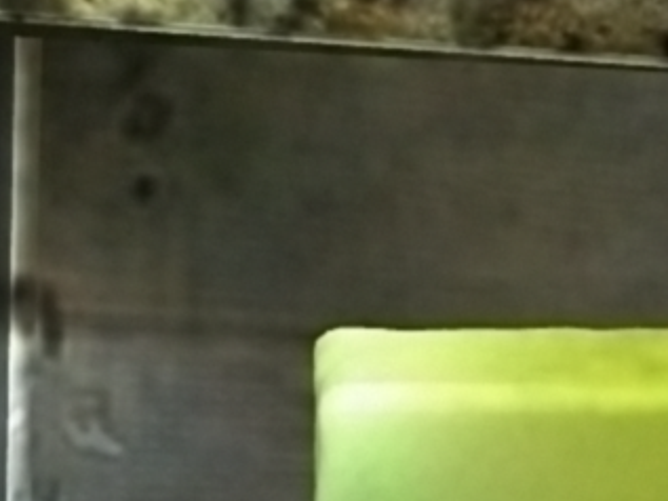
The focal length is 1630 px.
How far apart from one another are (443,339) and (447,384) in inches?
0.51

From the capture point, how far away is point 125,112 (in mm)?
370

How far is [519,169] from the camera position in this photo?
376 millimetres

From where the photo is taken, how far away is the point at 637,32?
8.39 inches

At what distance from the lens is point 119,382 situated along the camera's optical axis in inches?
15.21

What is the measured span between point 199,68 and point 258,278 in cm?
5.1

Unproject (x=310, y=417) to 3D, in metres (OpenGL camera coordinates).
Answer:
(-0.006, -0.040, -0.392)

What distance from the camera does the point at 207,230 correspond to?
378mm

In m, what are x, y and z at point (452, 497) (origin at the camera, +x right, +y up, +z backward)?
(0.010, -0.022, -0.143)

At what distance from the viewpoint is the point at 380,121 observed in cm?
37.2

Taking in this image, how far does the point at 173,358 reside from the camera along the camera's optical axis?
1.265 ft

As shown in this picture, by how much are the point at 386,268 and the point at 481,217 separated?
0.082ft

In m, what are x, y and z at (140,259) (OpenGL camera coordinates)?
(-0.045, -0.002, -0.379)

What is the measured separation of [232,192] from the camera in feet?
1.23

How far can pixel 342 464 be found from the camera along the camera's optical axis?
14.3 cm
